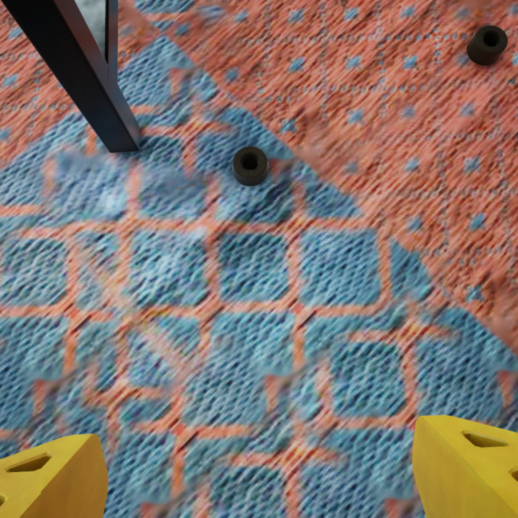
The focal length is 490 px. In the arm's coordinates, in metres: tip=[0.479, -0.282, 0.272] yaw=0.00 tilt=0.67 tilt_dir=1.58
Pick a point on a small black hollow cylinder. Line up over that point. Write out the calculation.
Small black hollow cylinder: pixel (483, 39)
Where the gripper would land: (263, 393)
Error right in the picture ~ 0.173 m
Error up in the picture ~ 0.236 m
Picture right, in the arm's axes = (cos(yaw), sin(yaw)) = (cos(0.00), sin(0.00)) = (1.000, 0.000)
Picture up, in the arm's axes = (-sin(yaw), cos(yaw)) = (0.000, 1.000)
Move = error right * picture right + error up * picture up = 0.173 * (1.000, 0.000) + 0.236 * (0.000, 1.000) = (0.173, 0.236) m
Goal = tip + move = (0.479, -0.282) + (0.173, 0.236) = (0.652, -0.046) m
Length of the move = sqrt(0.173**2 + 0.236**2) = 0.293 m
Lined up to begin with (within 0.02 m)? 0.293 >= 0.02, so no
